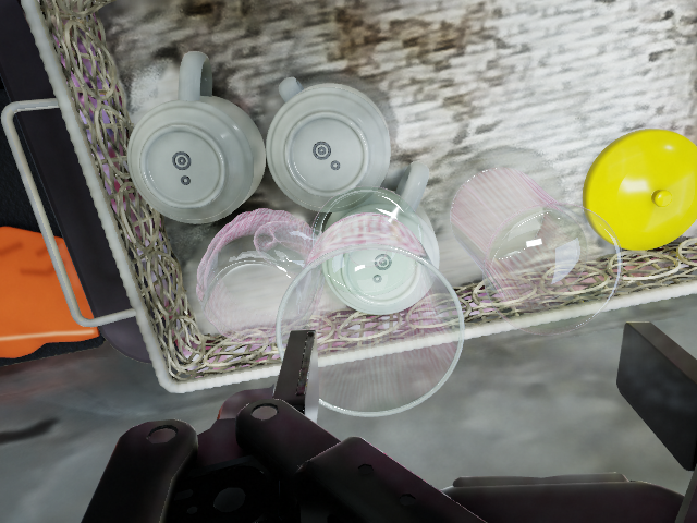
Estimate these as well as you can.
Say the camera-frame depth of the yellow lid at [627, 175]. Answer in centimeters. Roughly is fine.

37cm

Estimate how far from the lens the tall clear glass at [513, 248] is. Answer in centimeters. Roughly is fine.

28cm

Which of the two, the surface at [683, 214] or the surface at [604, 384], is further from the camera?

the surface at [683, 214]

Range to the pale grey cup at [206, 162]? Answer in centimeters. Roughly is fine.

34cm

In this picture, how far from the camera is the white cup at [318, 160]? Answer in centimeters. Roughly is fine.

34cm

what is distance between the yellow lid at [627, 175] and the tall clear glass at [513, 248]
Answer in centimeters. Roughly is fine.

15cm

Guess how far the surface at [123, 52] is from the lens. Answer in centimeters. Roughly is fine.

37cm

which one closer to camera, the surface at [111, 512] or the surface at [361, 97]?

the surface at [111, 512]

